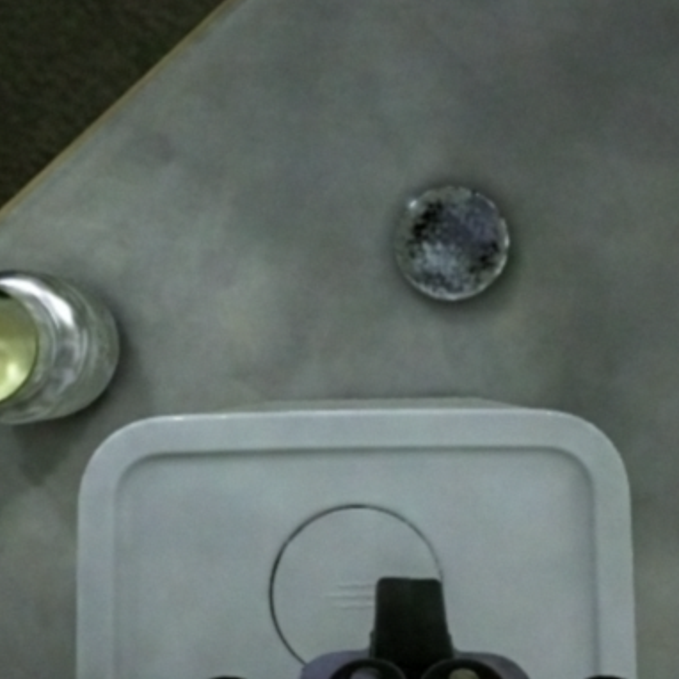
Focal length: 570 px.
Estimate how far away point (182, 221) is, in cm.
33.3
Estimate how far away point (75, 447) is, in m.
0.33
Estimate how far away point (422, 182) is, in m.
0.33
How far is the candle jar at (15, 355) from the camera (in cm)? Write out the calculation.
Actual size ≈ 7.7 cm
Opposite edges: (15, 270), (15, 424)
Size in pixels = 424 − 270 = 154 px
Distance = focal length × actual size / size in pixels = 570 × 7.7 / 154 = 28.5 cm
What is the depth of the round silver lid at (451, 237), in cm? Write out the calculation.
Actual size ≈ 6.4 cm
Opposite edges: (451, 186), (451, 299)
Size in pixels = 299 − 186 = 113 px
Distance = focal length × actual size / size in pixels = 570 × 6.4 / 113 = 32.3 cm
